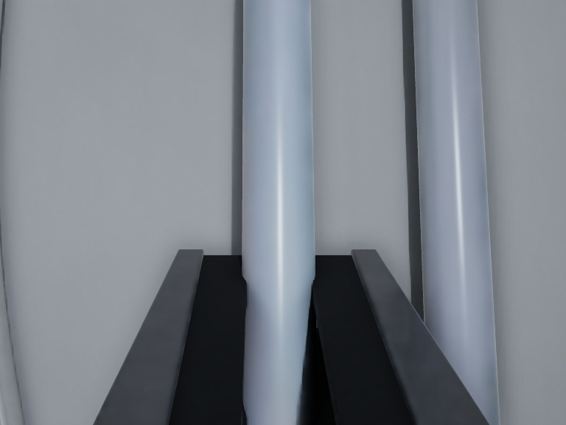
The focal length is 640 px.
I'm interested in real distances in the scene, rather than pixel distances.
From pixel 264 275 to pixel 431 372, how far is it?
1.24 inches

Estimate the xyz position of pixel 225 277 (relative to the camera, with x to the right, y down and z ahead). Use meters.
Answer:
(-0.009, 0.010, 0.101)

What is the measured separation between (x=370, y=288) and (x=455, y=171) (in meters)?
0.029

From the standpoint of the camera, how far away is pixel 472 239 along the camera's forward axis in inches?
4.34

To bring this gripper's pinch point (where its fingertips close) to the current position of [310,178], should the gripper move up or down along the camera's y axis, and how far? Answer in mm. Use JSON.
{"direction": "up", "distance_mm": 23}

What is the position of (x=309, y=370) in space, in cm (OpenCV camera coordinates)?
(0.4, 2.4, 9.7)

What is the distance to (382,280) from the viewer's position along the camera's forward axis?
0.099 meters

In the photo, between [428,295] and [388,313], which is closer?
[388,313]

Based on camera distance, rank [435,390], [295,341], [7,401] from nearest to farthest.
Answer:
[435,390]
[295,341]
[7,401]

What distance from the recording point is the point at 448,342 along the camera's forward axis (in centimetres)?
10.8

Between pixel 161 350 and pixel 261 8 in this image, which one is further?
pixel 261 8

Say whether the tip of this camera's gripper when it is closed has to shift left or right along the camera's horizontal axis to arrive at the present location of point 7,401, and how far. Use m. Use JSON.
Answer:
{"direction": "left", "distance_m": 0.050}

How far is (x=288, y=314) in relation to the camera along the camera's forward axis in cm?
9.6

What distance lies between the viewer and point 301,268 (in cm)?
9.9

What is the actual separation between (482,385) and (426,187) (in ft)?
0.114

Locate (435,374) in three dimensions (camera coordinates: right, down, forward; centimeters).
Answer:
(1.8, 1.9, 7.5)

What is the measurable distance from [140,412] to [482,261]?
67mm

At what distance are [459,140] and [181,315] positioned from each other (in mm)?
58

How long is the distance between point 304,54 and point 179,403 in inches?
2.44

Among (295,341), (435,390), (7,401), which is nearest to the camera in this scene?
(435,390)

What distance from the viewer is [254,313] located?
0.097 metres

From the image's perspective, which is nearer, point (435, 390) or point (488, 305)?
point (435, 390)

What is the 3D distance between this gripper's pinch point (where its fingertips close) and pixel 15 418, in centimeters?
5.3

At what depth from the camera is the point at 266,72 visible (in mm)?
104

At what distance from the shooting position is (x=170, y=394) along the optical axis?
70mm

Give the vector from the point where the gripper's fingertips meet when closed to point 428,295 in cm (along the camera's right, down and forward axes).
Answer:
(2.6, -0.3, 0.1)

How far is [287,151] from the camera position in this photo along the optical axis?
0.101m
